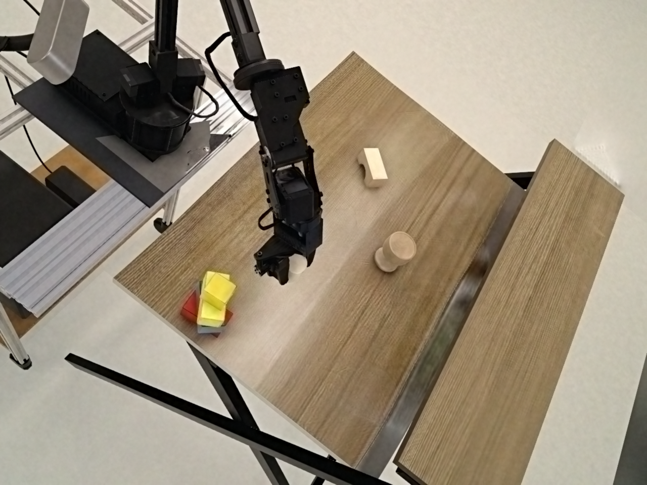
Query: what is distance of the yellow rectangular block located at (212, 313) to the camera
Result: 64.0 centimetres or so.
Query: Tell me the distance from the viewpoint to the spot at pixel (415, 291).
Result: 86.4 centimetres.
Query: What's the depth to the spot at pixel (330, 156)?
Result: Around 91.8 centimetres.
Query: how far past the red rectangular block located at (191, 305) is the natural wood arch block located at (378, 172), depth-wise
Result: Roughly 20.7 centimetres.
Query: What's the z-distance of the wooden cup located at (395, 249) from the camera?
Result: Roughly 84.9 centimetres.
